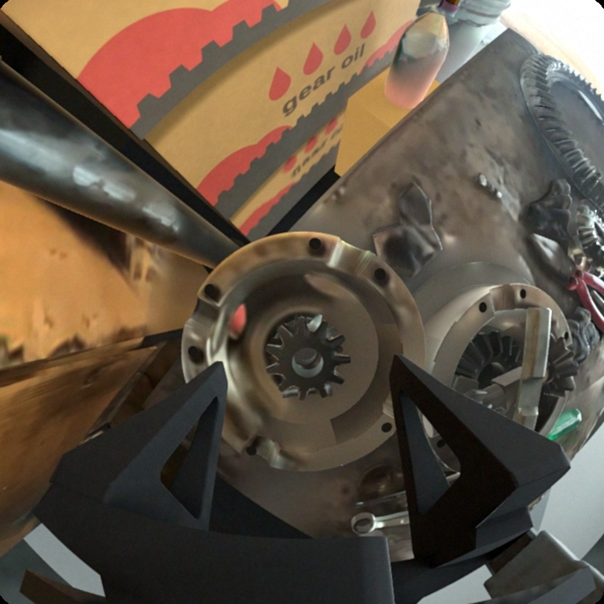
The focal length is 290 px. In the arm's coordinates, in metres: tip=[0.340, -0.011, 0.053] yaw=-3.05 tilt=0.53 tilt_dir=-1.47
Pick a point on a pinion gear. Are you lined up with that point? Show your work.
Pinion gear: at (300, 341)
Where the gripper would land: (308, 343)
Error right in the picture ≈ -0.005 m
Error up in the picture ≈ 0.000 m
Picture right, in the arm's axes = (cos(yaw), sin(yaw)) = (cos(-3.05), sin(-3.05)) = (-0.996, -0.091)
Picture up, in the arm's axes = (-sin(yaw), cos(yaw)) = (0.091, -0.996)
Move = error right × picture right + error up × picture up = -0.005 × (-0.996, -0.091) + 0.000 × (0.091, -0.996) = (0.005, 0.000) m
New position = tip + move = (0.340, -0.011) + (0.005, 0.000) = (0.345, -0.011) m
Distance to move = √(0.005² + 0.000²) = 0.005 m
Lined up (within 0.02 m)? 0.005 < 0.02, so yes
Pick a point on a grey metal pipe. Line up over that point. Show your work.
Grey metal pipe: at (82, 176)
Where the gripper would land: (308, 343)
Error right in the picture ≈ -0.258 m
Error up in the picture ≈ 0.174 m
Picture right, in the arm's axes = (cos(yaw), sin(yaw)) = (cos(-3.05), sin(-3.05)) = (-0.996, -0.091)
Picture up, in the arm's axes = (-sin(yaw), cos(yaw)) = (0.091, -0.996)
Move = error right × picture right + error up × picture up = -0.258 × (-0.996, -0.091) + 0.174 × (0.091, -0.996) = (0.273, -0.150) m
New position = tip + move = (0.340, -0.011) + (0.273, -0.150) = (0.613, -0.161) m
Distance to move = √(0.273² + (-0.150)²) = 0.311 m
Already lined up (within 0.02 m)? 0.311 ≥ 0.02, so no
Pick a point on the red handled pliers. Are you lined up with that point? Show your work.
Red handled pliers: at (575, 281)
Where the gripper would land: (308, 343)
Error right in the picture ≈ 0.319 m
Error up in the picture ≈ 0.049 m
Picture right, in the arm's axes = (cos(yaw), sin(yaw)) = (cos(-3.05), sin(-3.05)) = (-0.996, -0.091)
Picture up, in the arm's axes = (-sin(yaw), cos(yaw)) = (0.091, -0.996)
Move = error right × picture right + error up × picture up = 0.319 × (-0.996, -0.091) + 0.049 × (0.091, -0.996) = (-0.313, -0.078) m
New position = tip + move = (0.340, -0.011) + (-0.313, -0.078) = (0.027, -0.089) m
Distance to move = √((-0.313)² + (-0.078)²) = 0.323 m
Lined up (within 0.02 m)? 0.323 ≥ 0.02, so no
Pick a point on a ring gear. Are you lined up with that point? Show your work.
Ring gear: at (588, 186)
Where the gripper would land: (308, 343)
Error right in the picture ≈ 0.382 m
Error up in the picture ≈ 0.179 m
Picture right, in the arm's axes = (cos(yaw), sin(yaw)) = (cos(-3.05), sin(-3.05)) = (-0.996, -0.091)
Picture up, in the arm's axes = (-sin(yaw), cos(yaw)) = (0.091, -0.996)
Move = error right × picture right + error up × picture up = 0.382 × (-0.996, -0.091) + 0.179 × (0.091, -0.996) = (-0.364, -0.213) m
New position = tip + move = (0.340, -0.011) + (-0.364, -0.213) = (-0.024, -0.224) m
Distance to move = √((-0.364)² + (-0.213)²) = 0.422 m
Lined up (within 0.02 m)? 0.422 ≥ 0.02, so no
